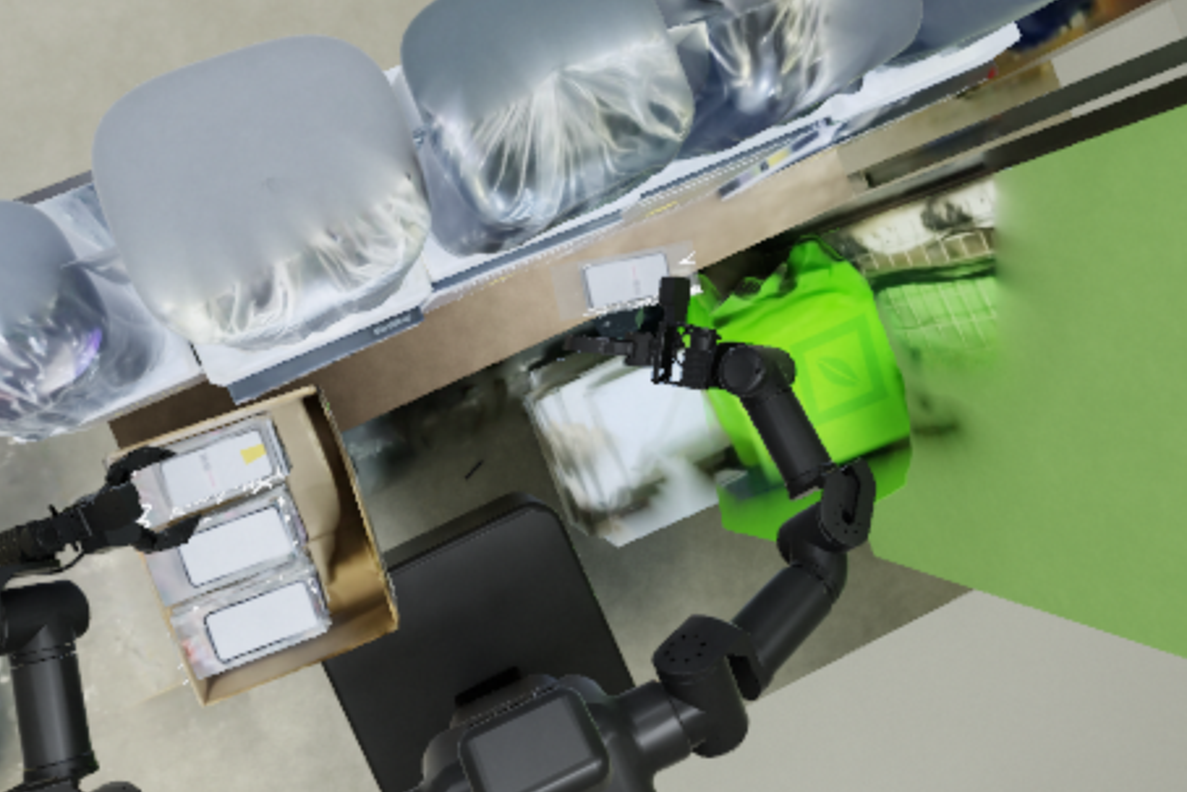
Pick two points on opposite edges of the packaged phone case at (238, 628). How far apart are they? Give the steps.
Actual span ~ 20.2 cm
Opposite edges: (183, 649), (316, 600)
Span in the image = sqrt((316 - 183)**2 + (649 - 600)**2) = 142 px
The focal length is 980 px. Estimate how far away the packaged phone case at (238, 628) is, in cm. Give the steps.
Distance = focal length * actual span / span in the image = 980 * 20.2 / 142 = 139.4 cm
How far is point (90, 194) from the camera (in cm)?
126.3
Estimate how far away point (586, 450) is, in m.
2.14
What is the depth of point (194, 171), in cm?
90.9
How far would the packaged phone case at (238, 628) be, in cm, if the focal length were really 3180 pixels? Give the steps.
Distance = focal length * actual span / span in the image = 3180 * 20.2 / 142 = 452.4 cm
